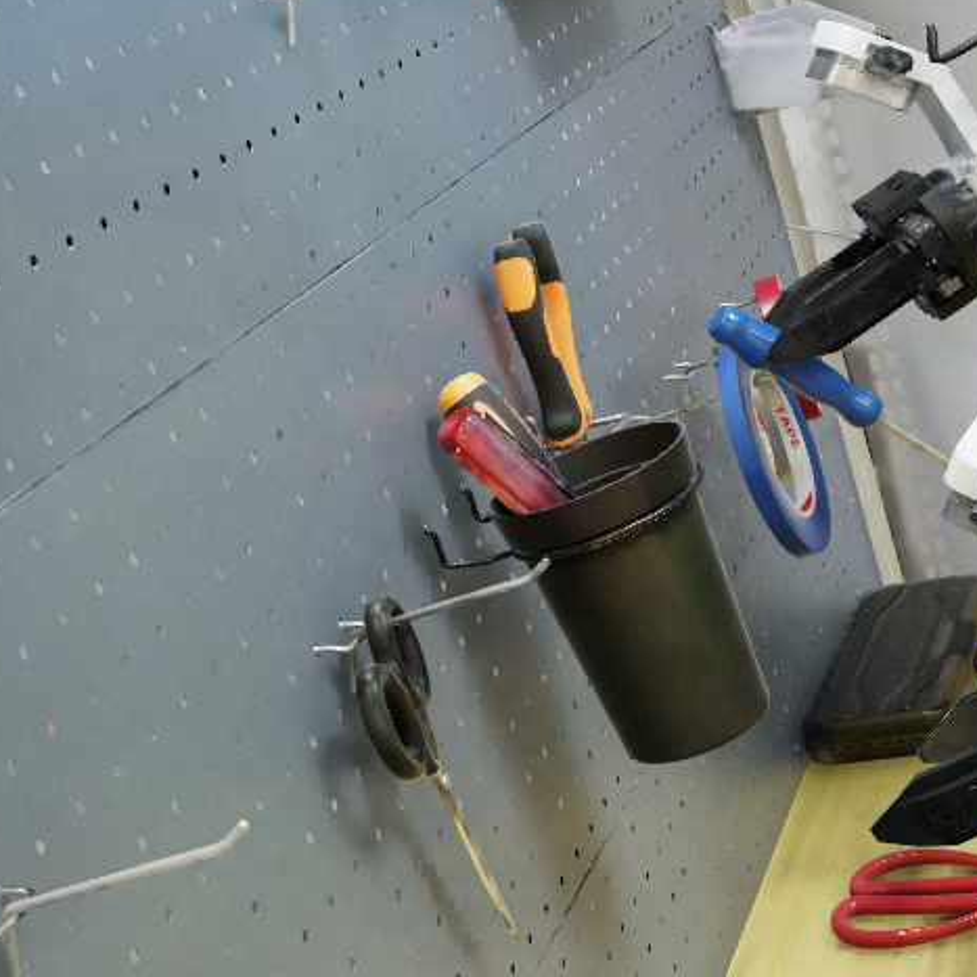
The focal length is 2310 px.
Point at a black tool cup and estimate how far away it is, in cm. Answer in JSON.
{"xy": [645, 647], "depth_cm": 91.2}
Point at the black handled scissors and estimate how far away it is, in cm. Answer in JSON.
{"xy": [404, 691], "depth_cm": 82.5}
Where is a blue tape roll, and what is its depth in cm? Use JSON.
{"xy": [783, 517], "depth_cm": 113.1}
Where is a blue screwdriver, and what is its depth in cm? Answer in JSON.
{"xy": [829, 392], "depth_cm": 106.0}
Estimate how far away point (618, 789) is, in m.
1.087
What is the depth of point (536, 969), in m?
0.959
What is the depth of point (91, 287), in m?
0.742
